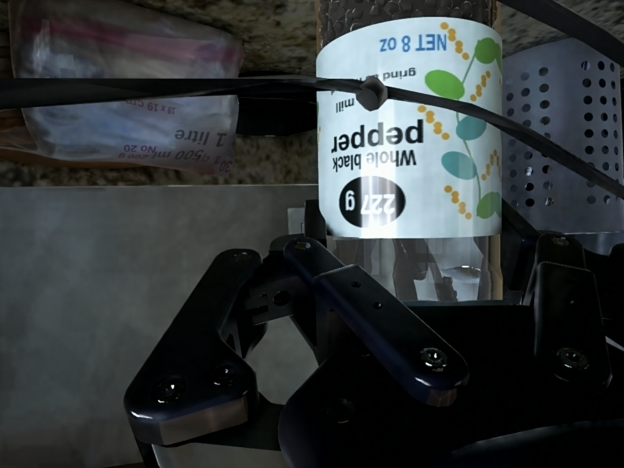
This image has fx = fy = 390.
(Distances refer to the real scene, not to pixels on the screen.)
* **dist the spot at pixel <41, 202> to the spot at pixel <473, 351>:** 58.0 cm
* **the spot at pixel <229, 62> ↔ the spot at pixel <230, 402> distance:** 32.8 cm
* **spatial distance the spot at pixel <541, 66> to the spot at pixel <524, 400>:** 39.0 cm
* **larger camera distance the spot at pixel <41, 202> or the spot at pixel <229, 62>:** The spot at pixel <41, 202>
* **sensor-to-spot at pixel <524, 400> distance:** 7.2 cm
